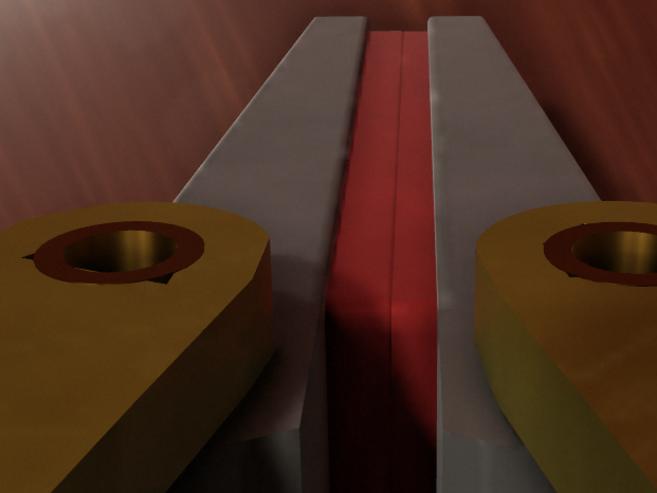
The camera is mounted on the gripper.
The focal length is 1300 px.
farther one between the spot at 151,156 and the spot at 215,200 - The spot at 151,156
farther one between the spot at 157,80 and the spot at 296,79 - The spot at 157,80
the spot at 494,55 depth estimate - 94 millimeters
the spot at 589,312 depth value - 41 millimeters
